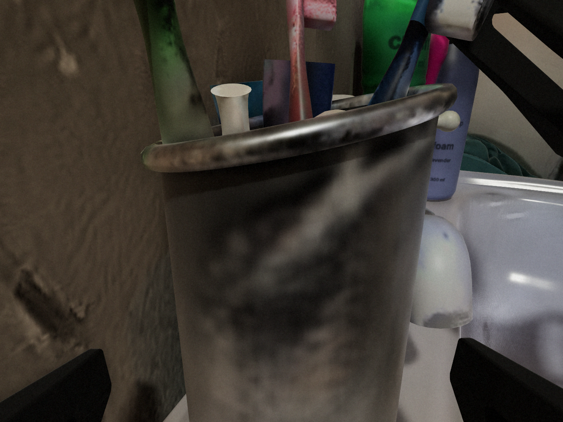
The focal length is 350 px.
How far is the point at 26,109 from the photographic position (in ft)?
0.255

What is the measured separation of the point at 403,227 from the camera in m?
0.071

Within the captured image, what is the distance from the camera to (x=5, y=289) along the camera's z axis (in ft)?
0.263

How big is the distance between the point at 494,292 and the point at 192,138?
1.371 ft

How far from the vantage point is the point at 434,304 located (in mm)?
117

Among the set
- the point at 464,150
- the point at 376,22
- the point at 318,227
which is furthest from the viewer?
the point at 464,150

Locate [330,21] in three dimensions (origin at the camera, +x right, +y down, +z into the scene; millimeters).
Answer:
(16, -62, 116)

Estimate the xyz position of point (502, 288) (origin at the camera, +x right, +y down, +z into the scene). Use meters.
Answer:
(0.241, 0.085, 0.386)

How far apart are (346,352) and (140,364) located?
0.085 m

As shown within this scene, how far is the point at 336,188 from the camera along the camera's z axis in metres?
0.059

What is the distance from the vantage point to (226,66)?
138mm

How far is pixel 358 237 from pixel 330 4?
0.088m

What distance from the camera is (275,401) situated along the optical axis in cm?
7.3

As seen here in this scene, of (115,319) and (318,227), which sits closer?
(318,227)

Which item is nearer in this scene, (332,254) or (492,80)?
(332,254)

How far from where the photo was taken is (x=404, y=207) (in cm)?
6.9

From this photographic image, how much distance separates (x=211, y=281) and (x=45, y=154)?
5.2 centimetres

